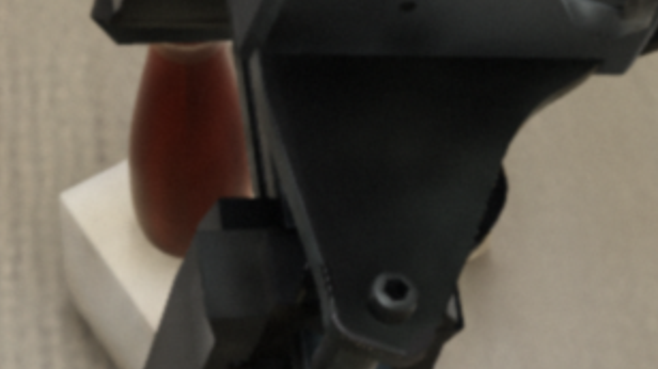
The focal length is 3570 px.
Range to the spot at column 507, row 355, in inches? 22.5 in.
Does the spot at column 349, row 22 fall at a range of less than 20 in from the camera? Yes.
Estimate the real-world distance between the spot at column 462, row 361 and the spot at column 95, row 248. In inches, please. 2.6 in.
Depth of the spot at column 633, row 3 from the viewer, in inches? 14.0 in.
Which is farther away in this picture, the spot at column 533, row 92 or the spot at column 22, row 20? The spot at column 22, row 20.
